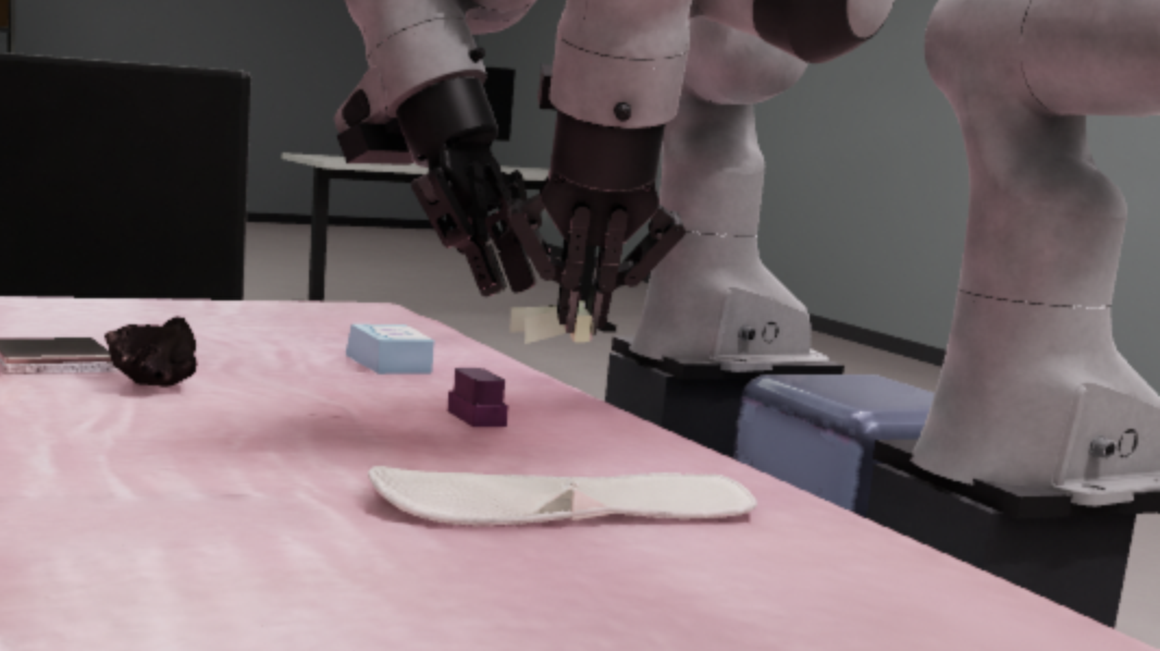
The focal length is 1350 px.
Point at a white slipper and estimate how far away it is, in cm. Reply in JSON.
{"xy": [421, 501], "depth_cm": 86.0}
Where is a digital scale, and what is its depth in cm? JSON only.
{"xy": [51, 351], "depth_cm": 124.1}
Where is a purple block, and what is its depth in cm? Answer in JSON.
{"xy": [473, 401], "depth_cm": 113.6}
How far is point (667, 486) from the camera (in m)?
0.955
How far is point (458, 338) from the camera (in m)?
1.581
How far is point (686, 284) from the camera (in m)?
1.462
